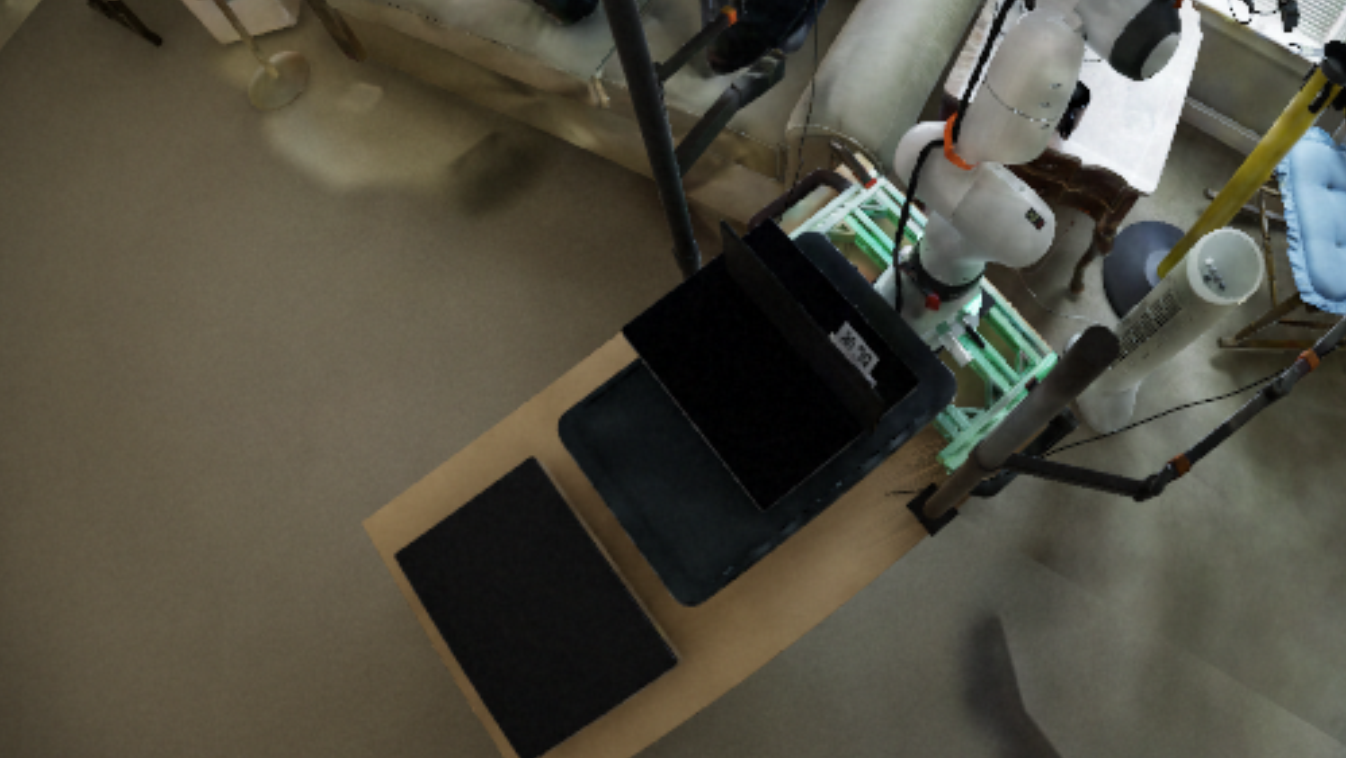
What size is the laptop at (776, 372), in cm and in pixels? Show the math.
Physical size: about 34.6 cm
Endpoints: (690, 277), (844, 448)
Apparent size = sqrt((844 - 690)^2 + (448 - 277)^2) = 230 px
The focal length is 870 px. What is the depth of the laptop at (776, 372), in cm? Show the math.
Depth = focal length * physical size / apparent size = 870 * 34.6 / 230 = 130.9 cm
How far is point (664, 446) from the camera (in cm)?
126.8
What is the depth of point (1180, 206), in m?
2.07
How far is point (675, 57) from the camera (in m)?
1.48
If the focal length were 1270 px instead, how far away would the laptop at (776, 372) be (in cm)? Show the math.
Depth = focal length * physical size / apparent size = 1270 * 34.6 / 230 = 191.1 cm
